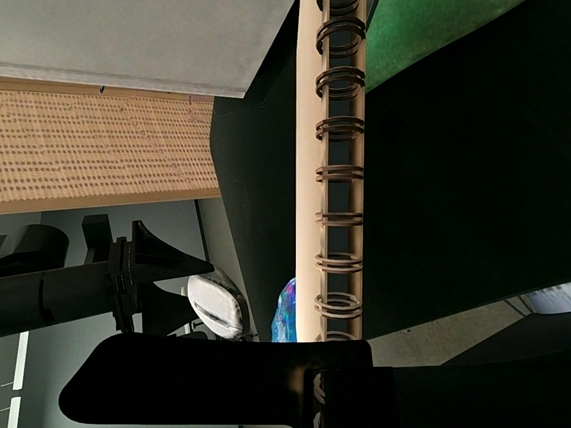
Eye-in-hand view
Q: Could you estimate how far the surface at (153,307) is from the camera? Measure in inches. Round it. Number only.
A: 12
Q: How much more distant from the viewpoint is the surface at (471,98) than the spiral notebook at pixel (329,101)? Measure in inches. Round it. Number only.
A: 4
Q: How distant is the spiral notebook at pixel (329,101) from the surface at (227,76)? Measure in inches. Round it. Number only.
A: 13
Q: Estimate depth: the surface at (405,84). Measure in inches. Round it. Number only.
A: 8
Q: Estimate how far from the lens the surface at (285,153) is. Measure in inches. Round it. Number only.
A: 15
